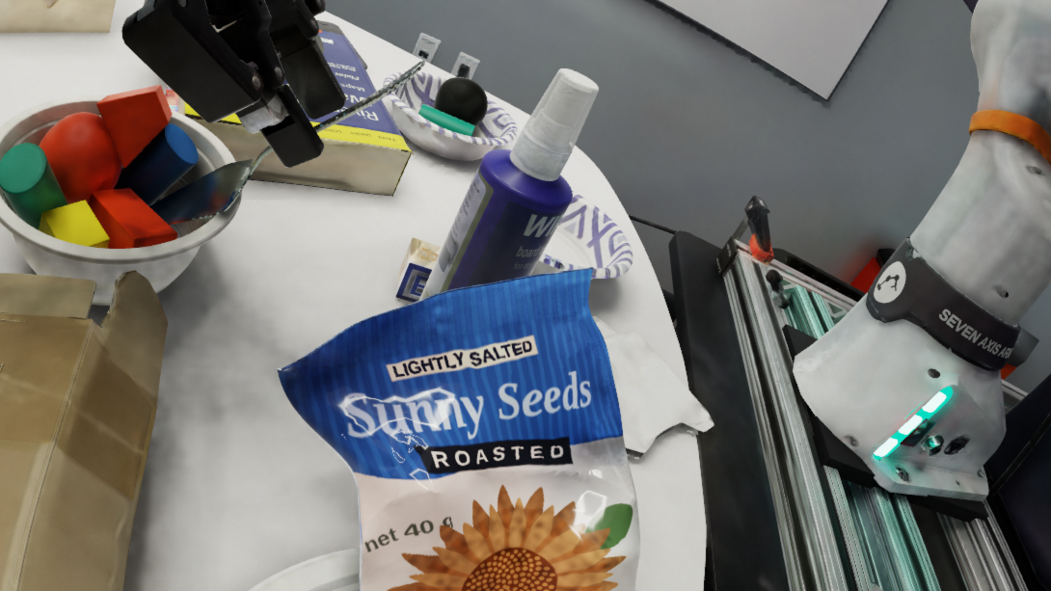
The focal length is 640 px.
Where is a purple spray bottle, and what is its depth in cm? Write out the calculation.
Position in the image: (507, 225)
Opposite edges: (460, 207), (545, 247)
Apparent size = √((545 − 460)² + (247 − 207)²) = 94 px
Actual size ≈ 4.9 cm
Depth = focal length × actual size ÷ apparent size = 640 × 4.9 ÷ 94 = 33.4 cm
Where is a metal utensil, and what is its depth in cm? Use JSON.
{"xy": [186, 201], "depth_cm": 30.5}
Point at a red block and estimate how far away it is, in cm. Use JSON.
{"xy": [119, 116], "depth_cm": 28.0}
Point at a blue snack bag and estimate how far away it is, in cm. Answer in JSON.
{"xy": [494, 439], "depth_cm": 23.5}
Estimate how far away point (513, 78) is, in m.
1.921
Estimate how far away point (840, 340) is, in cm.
45.8
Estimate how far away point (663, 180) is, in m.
2.020
